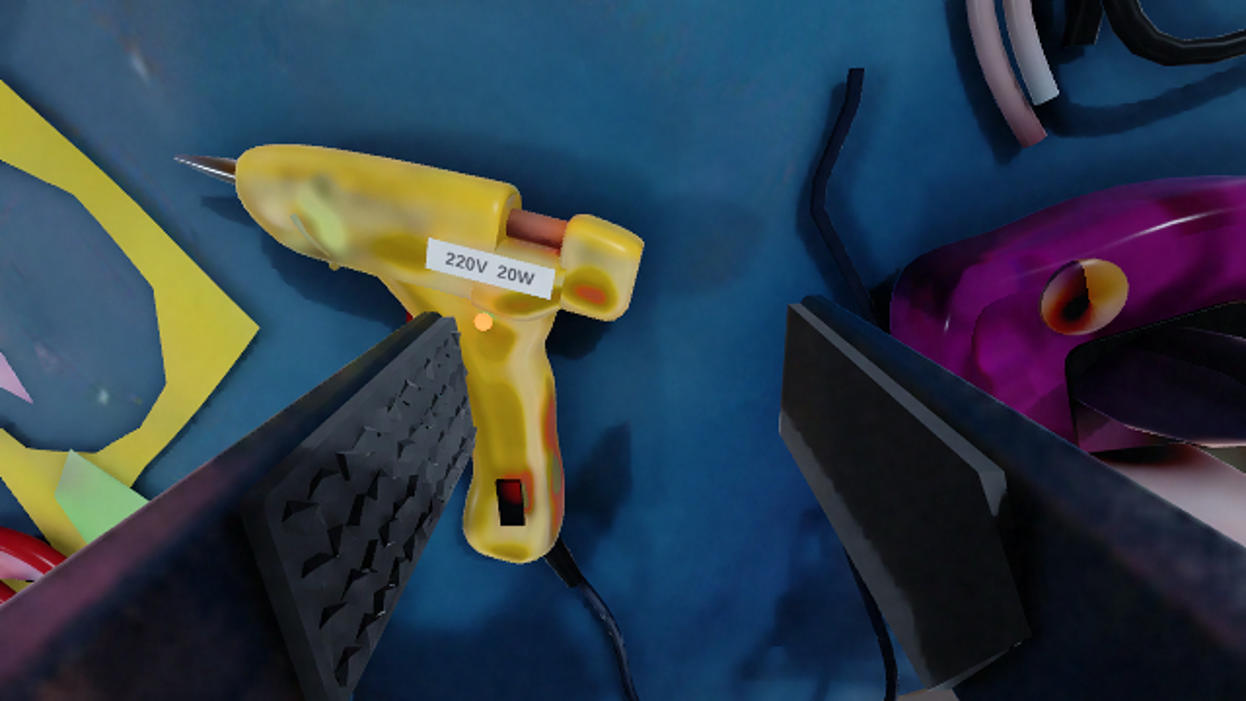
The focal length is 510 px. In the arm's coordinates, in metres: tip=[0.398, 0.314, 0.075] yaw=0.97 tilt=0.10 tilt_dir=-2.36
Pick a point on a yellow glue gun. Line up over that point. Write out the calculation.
Yellow glue gun: at (386, 209)
Spot straight below the gripper: (643, 292)
Gap right in the image ≈ -0.060 m
Gap up in the image ≈ 0.027 m
Image right, in the arm's axes = (cos(yaw), sin(yaw)) = (cos(0.97), sin(0.97)) = (0.565, 0.825)
Image up, in the arm's axes = (-sin(yaw), cos(yaw)) = (-0.825, 0.565)
Move = gap right × image right + gap up × image up = -0.060 × (0.565, 0.825) + 0.027 × (-0.825, 0.565) = (-0.056, -0.034) m
Target = tip + move = (0.398, 0.314) + (-0.056, -0.034) = (0.342, 0.280) m
Length of the move = √((-0.056)² + (-0.034)²) = 0.066 m
Lined up to begin with (within 0.02 m)? 0.066 ≥ 0.02, so no
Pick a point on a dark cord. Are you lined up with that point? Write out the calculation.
Dark cord: at (834, 152)
Spot straight below the gripper: (643, 292)
Gap right in the image ≈ 0.048 m
Gap up in the image ≈ 0.035 m
Image right, in the arm's axes = (cos(yaw), sin(yaw)) = (cos(0.97), sin(0.97)) = (0.565, 0.825)
Image up, in the arm's axes = (-sin(yaw), cos(yaw)) = (-0.825, 0.565)
Move = gap right × image right + gap up × image up = 0.048 × (0.565, 0.825) + 0.035 × (-0.825, 0.565) = (-0.002, 0.059) m
Target = tip + move = (0.398, 0.314) + (-0.002, 0.059) = (0.396, 0.373) m
Length of the move = √((-0.002)² + 0.059²) = 0.059 m
Lined up (within 0.02 m)? 0.059 ≥ 0.02, so no
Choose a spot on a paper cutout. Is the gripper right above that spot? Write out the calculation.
Paper cutout: at (199, 304)
Spot straight below the gripper: (643, 292)
Gap right in the image ≈ -0.139 m
Gap up in the image ≈ -0.001 m
Image right, in the arm's axes = (cos(yaw), sin(yaw)) = (cos(0.97), sin(0.97)) = (0.565, 0.825)
Image up, in the arm's axes = (-sin(yaw), cos(yaw)) = (-0.825, 0.565)
Move = gap right × image right + gap up × image up = -0.139 × (0.565, 0.825) + (-0.001) × (-0.825, 0.565) = (-0.078, -0.115) m
Target = tip + move = (0.398, 0.314) + (-0.078, -0.115) = (0.320, 0.199) m
Length of the move = √((-0.078)² + (-0.115)²) = 0.139 m
Lined up (within 0.02 m)? 0.139 ≥ 0.02, so no
